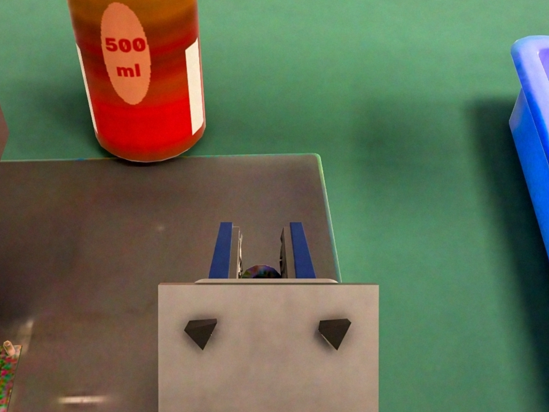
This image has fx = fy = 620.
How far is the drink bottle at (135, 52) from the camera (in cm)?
35.9
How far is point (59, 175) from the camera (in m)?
0.38
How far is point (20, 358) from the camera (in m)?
0.29
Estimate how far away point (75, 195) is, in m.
0.37
